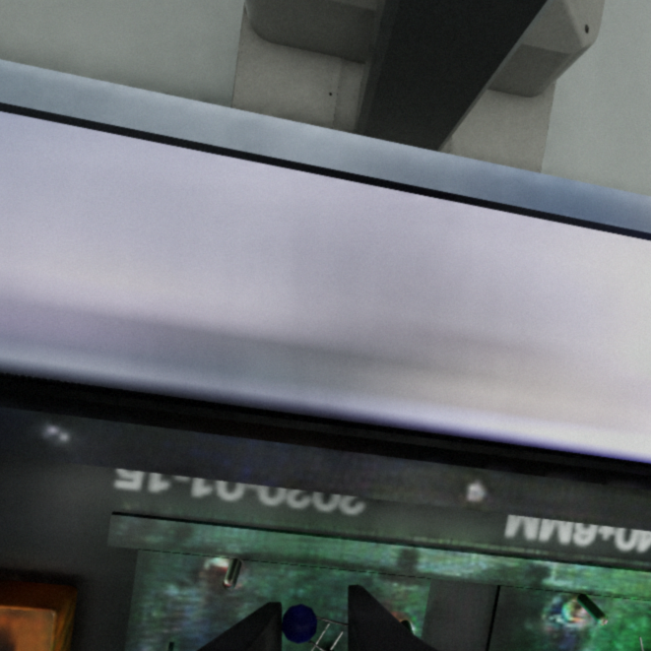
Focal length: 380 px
Input: Estimate, in the real 3D scene, the distance from pixel <5, 292> to pixel <447, 14>. Use cm.
Output: Roughly 36.6 cm.
Input: Estimate, in the real 3D scene, the distance from pixel <240, 511> to pixel <275, 422>. Use cm.
Output: Roughly 2.2 cm.
Input: Estimate, in the real 3D scene, the distance from pixel <293, 435> to pixel <99, 83>. Use cm.
Output: Roughly 27.2 cm.
Input: Does pixel <293, 435> fall at a range of less than 5 cm from the camera?
Output: No
Input: Farther one, pixel <447, 14> or pixel <240, 511>?
Output: Pixel <447, 14> lies farther out.
Input: What's the z-distance of pixel <567, 82> from the camera, in cm?
Output: Pixel <567, 82> sits about 87.6 cm away.
Input: Is pixel <99, 83> in excess of 11 cm from the lens?
Output: Yes
Input: pixel <275, 422> further than 6 cm from cam
Output: Yes
